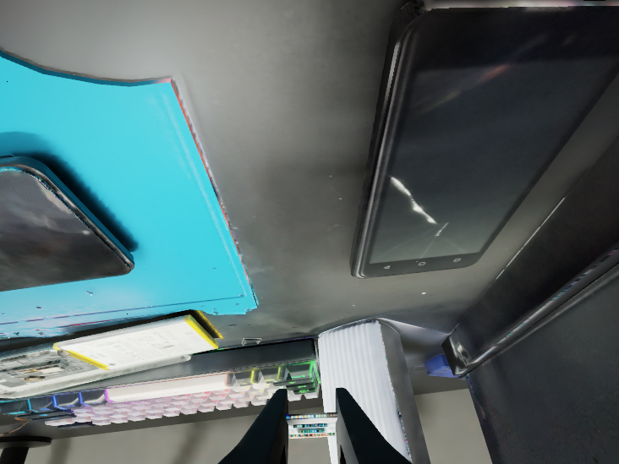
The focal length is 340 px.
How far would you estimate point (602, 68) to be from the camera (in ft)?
0.360

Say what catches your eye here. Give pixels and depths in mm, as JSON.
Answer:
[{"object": "white phone battery", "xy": [145, 344], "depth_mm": 256}, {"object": "black phone", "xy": [460, 170], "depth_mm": 142}]

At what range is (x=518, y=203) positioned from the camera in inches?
6.48

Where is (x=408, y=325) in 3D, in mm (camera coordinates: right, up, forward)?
(92, -87, 320)

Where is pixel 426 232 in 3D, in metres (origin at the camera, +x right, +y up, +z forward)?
(0.060, 0.000, 0.177)

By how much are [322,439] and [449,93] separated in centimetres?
66.1

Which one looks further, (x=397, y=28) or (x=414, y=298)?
(x=414, y=298)

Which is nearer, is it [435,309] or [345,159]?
[345,159]

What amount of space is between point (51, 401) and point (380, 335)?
305mm

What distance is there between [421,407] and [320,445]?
195 mm

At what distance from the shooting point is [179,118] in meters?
0.118

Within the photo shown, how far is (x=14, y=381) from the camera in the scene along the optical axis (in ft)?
0.945

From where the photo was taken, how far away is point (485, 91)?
0.367 feet

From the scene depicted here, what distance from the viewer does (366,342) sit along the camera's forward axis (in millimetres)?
282

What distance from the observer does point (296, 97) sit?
0.391ft

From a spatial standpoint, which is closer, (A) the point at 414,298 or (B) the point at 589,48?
(B) the point at 589,48

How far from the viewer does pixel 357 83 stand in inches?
4.61
